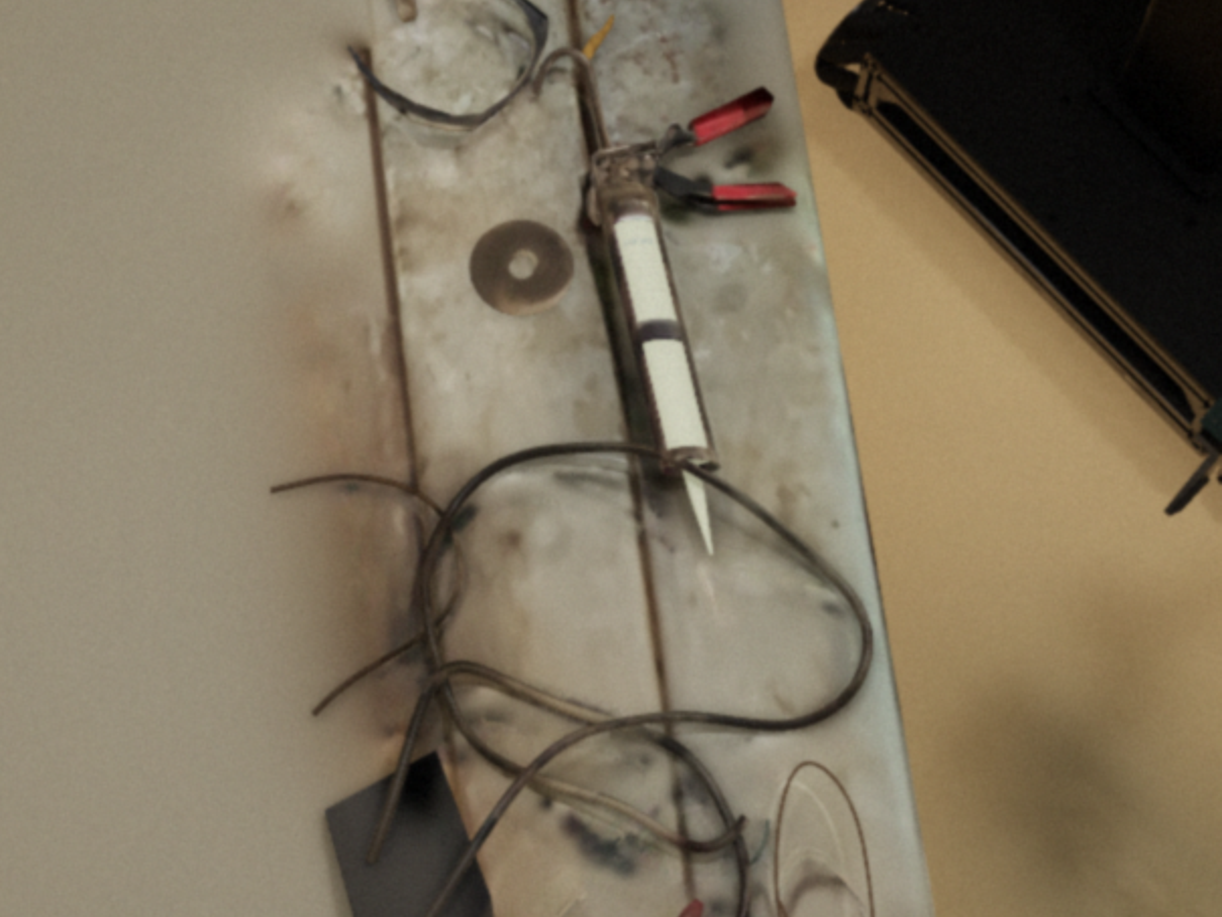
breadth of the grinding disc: 0.09 meters
